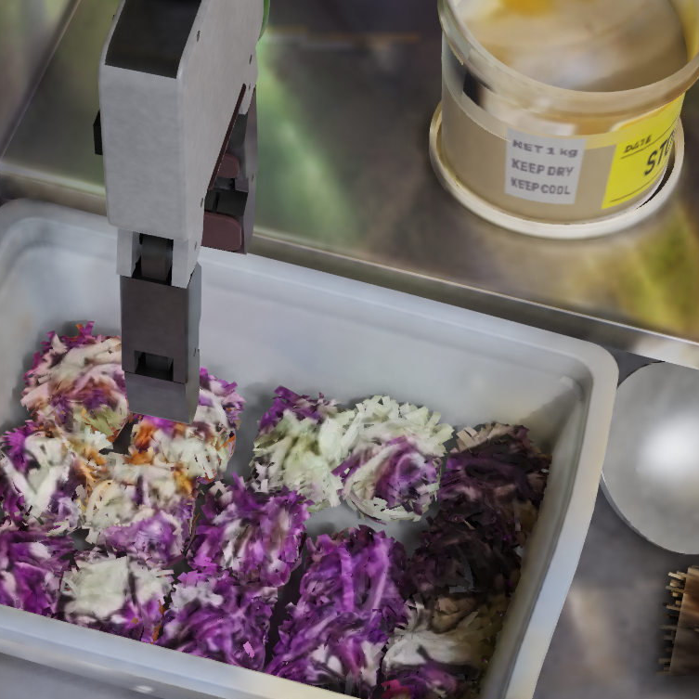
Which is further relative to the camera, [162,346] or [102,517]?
[102,517]

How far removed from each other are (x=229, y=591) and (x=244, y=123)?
31.9cm

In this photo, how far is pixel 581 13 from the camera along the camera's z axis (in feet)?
5.452

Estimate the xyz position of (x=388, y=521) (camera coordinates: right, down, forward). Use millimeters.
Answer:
(24, 106, 1689)

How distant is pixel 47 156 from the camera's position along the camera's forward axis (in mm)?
1700

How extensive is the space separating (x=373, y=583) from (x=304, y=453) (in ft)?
0.328

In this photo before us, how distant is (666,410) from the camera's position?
1.714m

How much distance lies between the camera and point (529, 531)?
1.653 metres

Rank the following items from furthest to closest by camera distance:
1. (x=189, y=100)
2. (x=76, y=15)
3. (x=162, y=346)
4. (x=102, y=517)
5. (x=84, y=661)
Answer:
1. (x=76, y=15)
2. (x=102, y=517)
3. (x=84, y=661)
4. (x=162, y=346)
5. (x=189, y=100)

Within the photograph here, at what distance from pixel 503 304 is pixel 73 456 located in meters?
0.277

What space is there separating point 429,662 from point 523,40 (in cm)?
37.9

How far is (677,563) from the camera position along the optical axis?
5.539ft

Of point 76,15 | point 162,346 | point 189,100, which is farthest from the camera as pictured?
point 76,15

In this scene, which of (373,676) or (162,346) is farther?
(373,676)

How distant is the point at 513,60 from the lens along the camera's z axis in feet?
5.376

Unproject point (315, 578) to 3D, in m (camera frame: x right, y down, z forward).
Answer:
(-0.020, 0.136, 1.618)

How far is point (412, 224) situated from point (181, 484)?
21.3 cm

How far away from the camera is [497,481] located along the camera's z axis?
1.657 m

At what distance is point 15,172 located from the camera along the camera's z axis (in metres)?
1.692

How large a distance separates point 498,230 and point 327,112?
140 mm

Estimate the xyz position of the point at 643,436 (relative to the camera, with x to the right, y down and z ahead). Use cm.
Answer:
(18.5, 5.5, 171.4)

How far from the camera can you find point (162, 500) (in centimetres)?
164.4

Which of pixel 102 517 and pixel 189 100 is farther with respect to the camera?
pixel 102 517
